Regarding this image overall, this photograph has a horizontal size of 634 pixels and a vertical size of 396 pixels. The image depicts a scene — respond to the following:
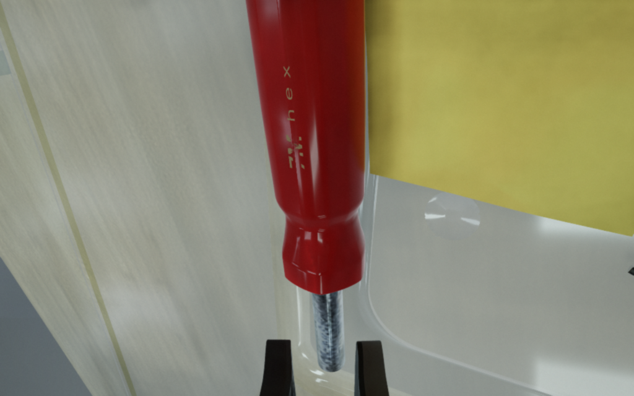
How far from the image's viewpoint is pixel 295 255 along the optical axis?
139 millimetres

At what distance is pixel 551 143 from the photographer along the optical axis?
0.107 metres

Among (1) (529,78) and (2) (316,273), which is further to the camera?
(2) (316,273)

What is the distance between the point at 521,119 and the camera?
108 millimetres

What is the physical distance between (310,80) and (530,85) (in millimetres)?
50

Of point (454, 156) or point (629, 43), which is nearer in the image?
point (629, 43)

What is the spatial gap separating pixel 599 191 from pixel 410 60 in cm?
5.5

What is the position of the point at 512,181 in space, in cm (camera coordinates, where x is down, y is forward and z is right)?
(-0.4, 11.6, 5.1)

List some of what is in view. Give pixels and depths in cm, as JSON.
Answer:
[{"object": "red nut driver", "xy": [316, 56], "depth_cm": 10.1}]

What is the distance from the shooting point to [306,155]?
0.377ft

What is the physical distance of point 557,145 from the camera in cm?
10.7

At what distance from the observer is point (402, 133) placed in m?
0.123

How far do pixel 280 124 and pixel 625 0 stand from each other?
7.6 centimetres

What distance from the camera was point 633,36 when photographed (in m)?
0.090

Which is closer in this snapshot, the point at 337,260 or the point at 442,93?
the point at 442,93

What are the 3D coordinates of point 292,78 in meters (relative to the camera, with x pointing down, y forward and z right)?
(-0.028, 0.104, -0.006)

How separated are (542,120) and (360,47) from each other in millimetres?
46

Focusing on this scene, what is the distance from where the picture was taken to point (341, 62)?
10.4 cm
